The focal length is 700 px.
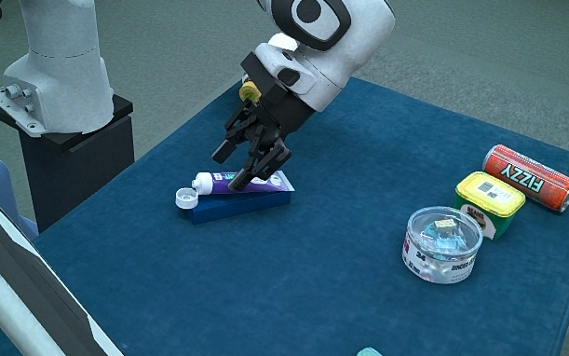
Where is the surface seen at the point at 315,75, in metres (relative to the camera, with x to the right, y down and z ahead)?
(0.042, -0.141, 0.962)

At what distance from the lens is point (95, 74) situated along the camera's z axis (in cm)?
117.6

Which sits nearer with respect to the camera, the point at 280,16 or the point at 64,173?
the point at 280,16

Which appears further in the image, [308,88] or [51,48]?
[51,48]

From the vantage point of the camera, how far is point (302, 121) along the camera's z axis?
1.004 meters

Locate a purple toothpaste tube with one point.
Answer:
(208,184)

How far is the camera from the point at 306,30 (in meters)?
0.917

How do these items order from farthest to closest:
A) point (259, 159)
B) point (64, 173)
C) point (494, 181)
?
point (64, 173)
point (494, 181)
point (259, 159)

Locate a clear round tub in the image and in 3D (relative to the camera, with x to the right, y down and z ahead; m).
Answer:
[440, 266], at (0.219, 0.123, 0.978)

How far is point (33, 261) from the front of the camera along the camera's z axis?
1.316 ft

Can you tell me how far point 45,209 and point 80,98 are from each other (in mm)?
280

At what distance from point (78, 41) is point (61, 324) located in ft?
2.680

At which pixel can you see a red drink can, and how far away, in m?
[502, 160], 1.161 m

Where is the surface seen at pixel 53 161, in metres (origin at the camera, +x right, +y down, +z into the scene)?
(-0.406, -0.029, 1.233)

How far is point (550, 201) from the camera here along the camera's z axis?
112.3 cm

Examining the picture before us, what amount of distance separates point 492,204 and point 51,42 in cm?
72.3

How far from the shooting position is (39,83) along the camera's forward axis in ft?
3.766

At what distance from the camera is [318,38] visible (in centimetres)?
92.4

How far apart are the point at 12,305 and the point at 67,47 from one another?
2.642ft

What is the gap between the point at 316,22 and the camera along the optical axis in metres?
0.914
